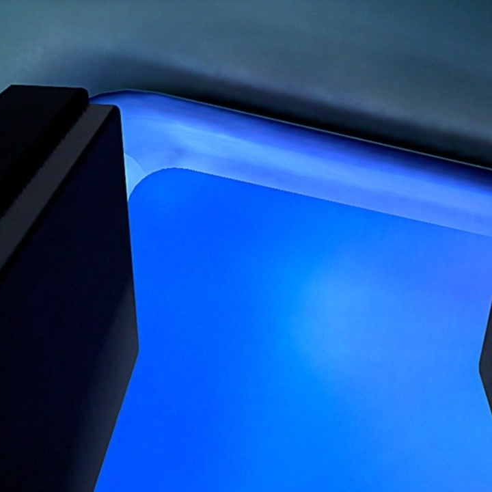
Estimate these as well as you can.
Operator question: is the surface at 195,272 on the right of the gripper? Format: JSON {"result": false}
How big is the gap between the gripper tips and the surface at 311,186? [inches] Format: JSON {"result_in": 5.0}
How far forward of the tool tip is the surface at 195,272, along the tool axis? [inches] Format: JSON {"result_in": 4.5}
